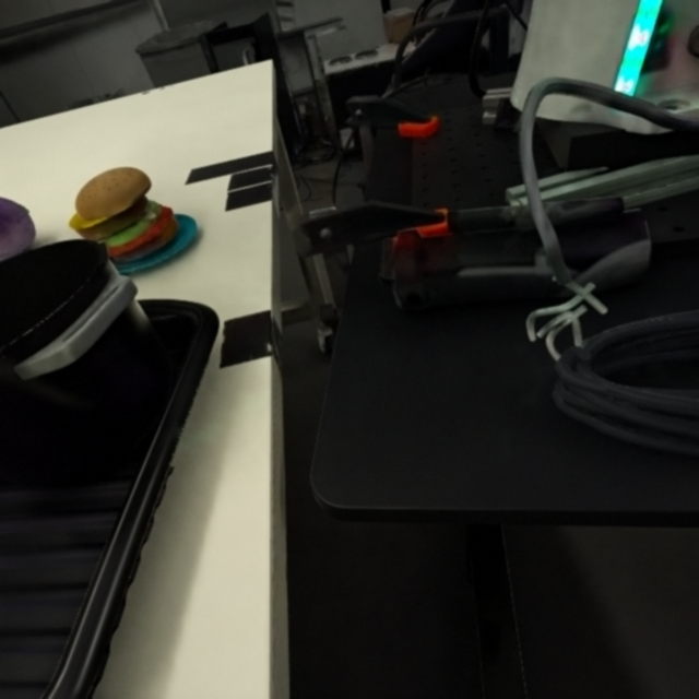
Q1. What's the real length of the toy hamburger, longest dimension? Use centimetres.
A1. 6.5

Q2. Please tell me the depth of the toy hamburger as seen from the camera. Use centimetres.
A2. 38.3

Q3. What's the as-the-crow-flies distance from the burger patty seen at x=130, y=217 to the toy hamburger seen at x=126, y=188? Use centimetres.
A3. 2.5

